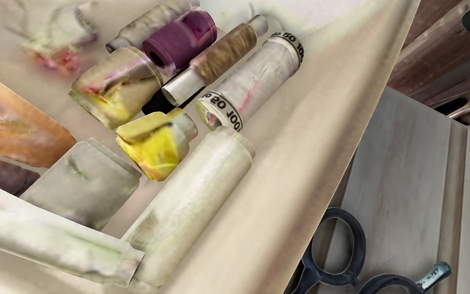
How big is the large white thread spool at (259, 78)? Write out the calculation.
Actual size: about 5.2 cm
Edge pixels: (206, 125), (301, 43)
Size in pixels = sqrt((301 - 206)^2 + (125 - 43)^2) = 125 px
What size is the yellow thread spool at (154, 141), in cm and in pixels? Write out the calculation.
Actual size: about 2.4 cm
Edge pixels: (133, 161), (187, 113)
Size in pixels = sqrt((187 - 133)^2 + (161 - 113)^2) = 72 px
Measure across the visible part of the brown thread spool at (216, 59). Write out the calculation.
Actual size: about 1.1 cm
Edge pixels: (207, 48), (226, 71)
Size in pixels = sqrt((226 - 207)^2 + (71 - 48)^2) = 30 px
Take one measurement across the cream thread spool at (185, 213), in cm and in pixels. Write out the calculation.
Actual size: about 1.9 cm
Edge pixels: (158, 193), (205, 228)
Size in pixels = sqrt((205 - 158)^2 + (228 - 193)^2) = 59 px
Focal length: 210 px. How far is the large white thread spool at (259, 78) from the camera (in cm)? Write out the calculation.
Depth = focal length * actual size / size in pixels = 210 * 5.2 / 125 = 8.7 cm
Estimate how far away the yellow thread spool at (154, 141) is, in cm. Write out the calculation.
Depth = focal length * actual size / size in pixels = 210 * 2.4 / 72 = 7.0 cm
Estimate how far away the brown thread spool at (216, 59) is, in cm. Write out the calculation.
Depth = focal length * actual size / size in pixels = 210 * 1.1 / 30 = 7.7 cm
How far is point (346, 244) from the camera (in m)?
0.09
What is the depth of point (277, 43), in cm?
8.8
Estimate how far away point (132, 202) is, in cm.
7.9
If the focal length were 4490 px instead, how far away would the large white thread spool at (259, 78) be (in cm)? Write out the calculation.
Depth = focal length * actual size / size in pixels = 4490 * 5.2 / 125 = 186.8 cm
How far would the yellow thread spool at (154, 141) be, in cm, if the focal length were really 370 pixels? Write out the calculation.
Depth = focal length * actual size / size in pixels = 370 * 2.4 / 72 = 12.3 cm
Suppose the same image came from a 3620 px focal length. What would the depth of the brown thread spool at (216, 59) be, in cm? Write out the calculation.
Depth = focal length * actual size / size in pixels = 3620 * 1.1 / 30 = 132.7 cm
